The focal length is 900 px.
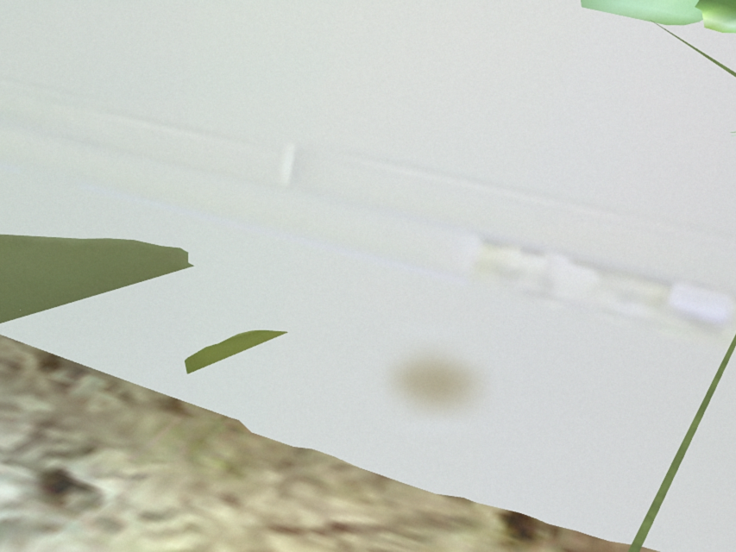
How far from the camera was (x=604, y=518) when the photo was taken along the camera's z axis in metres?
0.188

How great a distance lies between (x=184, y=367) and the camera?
8.41 inches

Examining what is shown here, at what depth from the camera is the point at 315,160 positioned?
0.200 meters

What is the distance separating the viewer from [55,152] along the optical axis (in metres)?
0.219

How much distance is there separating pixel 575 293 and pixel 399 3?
0.237 feet

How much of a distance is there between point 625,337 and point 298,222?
75 millimetres

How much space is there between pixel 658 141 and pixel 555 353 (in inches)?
1.88

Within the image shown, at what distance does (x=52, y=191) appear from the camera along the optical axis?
0.220m

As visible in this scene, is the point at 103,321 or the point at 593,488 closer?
the point at 593,488

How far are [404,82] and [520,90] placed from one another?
0.025 meters

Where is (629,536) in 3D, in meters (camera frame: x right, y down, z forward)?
(0.054, 0.054, 0.187)

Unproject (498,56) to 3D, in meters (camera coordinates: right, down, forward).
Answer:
(0.027, -0.046, 0.187)

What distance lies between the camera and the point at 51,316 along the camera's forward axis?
22.3 cm

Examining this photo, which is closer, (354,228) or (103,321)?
(354,228)

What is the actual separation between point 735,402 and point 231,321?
110 mm

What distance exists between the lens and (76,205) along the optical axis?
21.9 centimetres

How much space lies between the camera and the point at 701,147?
177 mm

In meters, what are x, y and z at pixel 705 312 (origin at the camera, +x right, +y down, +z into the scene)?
(0.067, 0.007, 0.179)

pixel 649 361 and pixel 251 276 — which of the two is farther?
pixel 251 276

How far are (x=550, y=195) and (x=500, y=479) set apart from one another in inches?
2.44

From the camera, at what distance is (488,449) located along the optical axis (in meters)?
0.194
